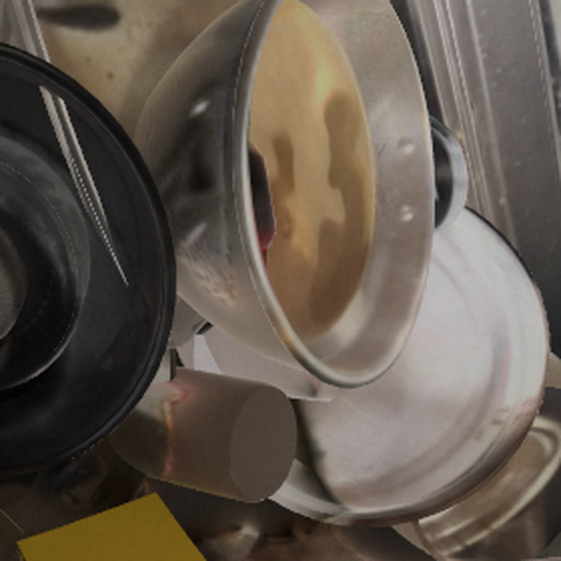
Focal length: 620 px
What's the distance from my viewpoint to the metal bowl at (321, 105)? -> Approximately 25.6 centimeters.
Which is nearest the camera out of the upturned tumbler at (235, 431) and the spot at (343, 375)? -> The spot at (343, 375).
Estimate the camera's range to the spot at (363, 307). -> Approximately 28.5 centimeters.
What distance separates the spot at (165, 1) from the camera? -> Approximately 23.3 centimeters.
